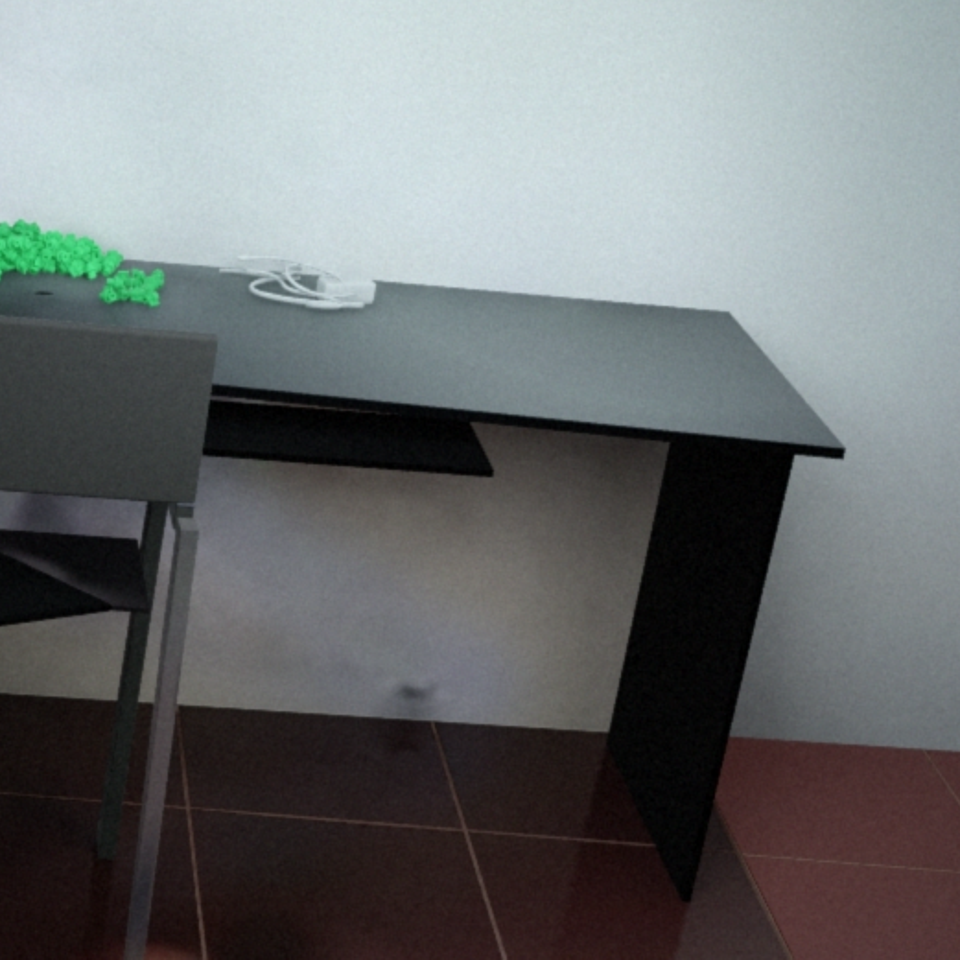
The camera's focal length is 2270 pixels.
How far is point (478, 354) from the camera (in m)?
3.001
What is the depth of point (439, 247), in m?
3.217
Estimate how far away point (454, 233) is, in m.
3.211
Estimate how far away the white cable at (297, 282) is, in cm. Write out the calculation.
Actual size ≈ 20.1 cm
Edges: (234, 269), (373, 298)
Size in the image = √((373 − 234)² + (298 − 269)²) = 142 px
Distance from the camera = focal length × actual size ÷ size in the image = 2270 × 20.1 ÷ 142 = 321.3 cm
